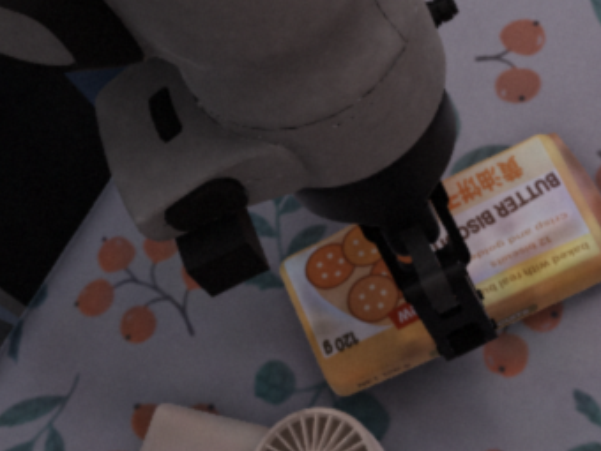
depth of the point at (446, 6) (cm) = 49
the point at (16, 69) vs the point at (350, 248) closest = point at (350, 248)
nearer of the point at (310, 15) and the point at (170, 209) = point at (310, 15)
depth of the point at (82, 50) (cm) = 44
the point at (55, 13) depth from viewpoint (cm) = 42
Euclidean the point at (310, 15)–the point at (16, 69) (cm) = 52
